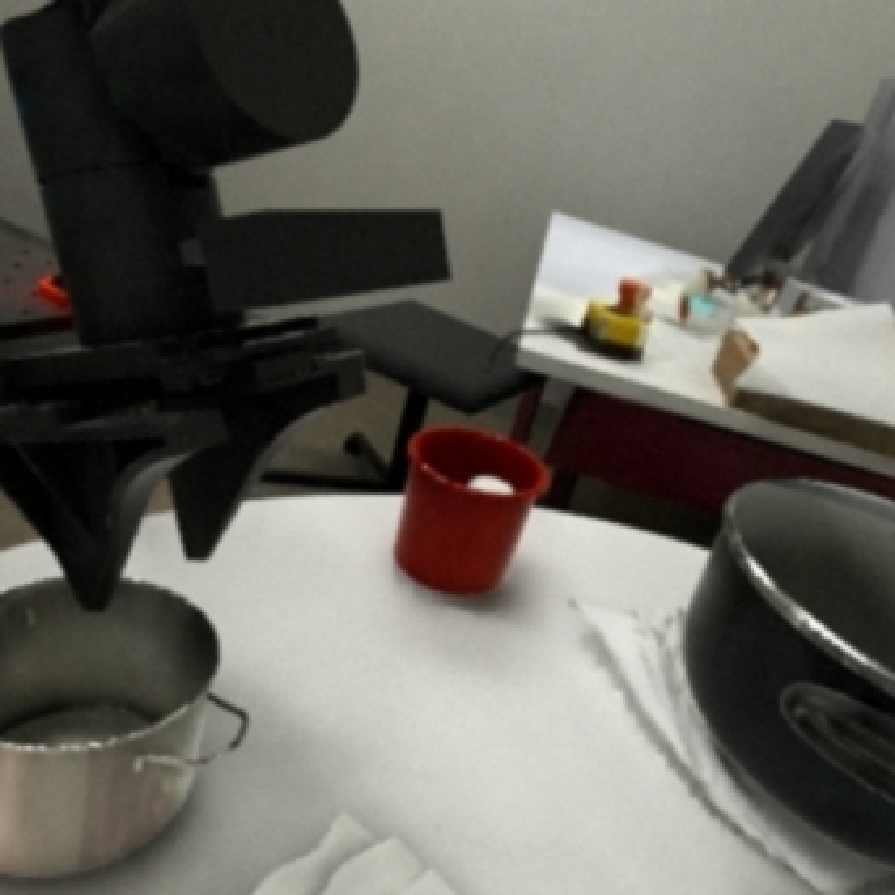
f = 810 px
The red cup at pixel x=472, y=524 or the silver pot at pixel x=17, y=728, which one's closer?
Answer:
The silver pot.
The red cup at pixel x=472, y=524: how long?
Answer:
About 4.5 inches.
Quick check: the red cup at pixel x=472, y=524 wider than 1 inch? Write 1 for yes and 0 for no.
Answer:
1
